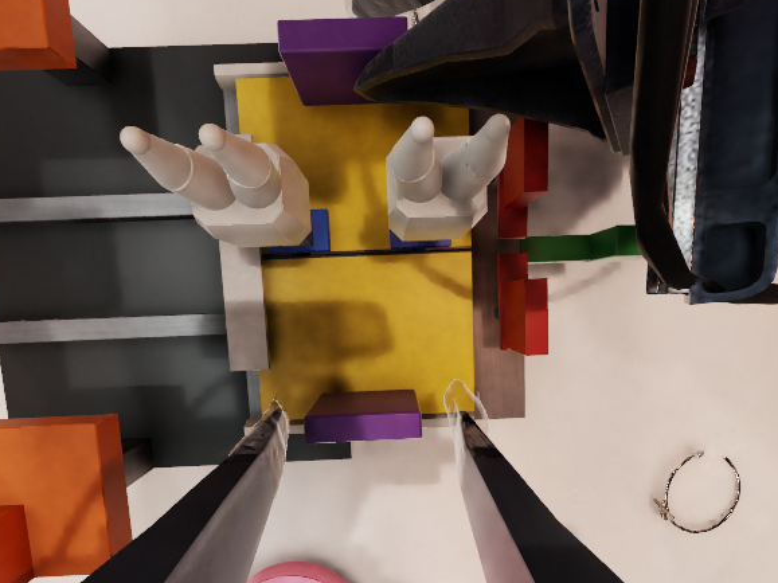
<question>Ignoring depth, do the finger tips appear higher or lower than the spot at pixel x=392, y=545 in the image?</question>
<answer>In the image, the finger tips appear higher than the spot at pixel x=392, y=545.</answer>
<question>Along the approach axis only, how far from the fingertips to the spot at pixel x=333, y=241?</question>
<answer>Roughly 0.047 metres.</answer>
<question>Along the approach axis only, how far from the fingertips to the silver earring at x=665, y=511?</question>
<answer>Roughly 0.020 metres.</answer>
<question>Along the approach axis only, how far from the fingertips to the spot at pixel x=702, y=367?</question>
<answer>Roughly 0.068 metres.</answer>
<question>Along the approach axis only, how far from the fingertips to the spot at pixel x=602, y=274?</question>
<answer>Roughly 0.094 metres.</answer>
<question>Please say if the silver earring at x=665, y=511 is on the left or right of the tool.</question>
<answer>Easy: right.</answer>
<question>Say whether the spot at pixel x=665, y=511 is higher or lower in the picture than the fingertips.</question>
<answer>The spot at pixel x=665, y=511 is lower in the picture.</answer>
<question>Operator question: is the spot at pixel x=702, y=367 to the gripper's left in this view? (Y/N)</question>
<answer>N</answer>
